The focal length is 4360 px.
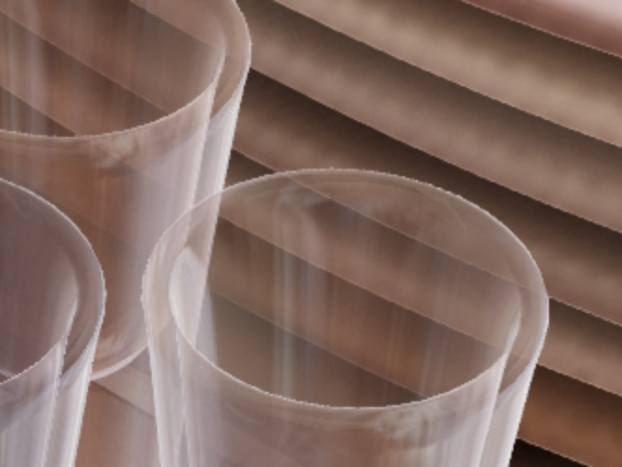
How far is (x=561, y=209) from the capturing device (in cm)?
40.2

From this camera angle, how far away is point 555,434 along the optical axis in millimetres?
417

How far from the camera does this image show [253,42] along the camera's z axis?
41.9 centimetres

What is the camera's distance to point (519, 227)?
40.9 cm

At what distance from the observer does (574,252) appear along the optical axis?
40.5 cm

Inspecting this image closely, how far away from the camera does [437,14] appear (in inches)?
15.96

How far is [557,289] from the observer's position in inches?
15.91
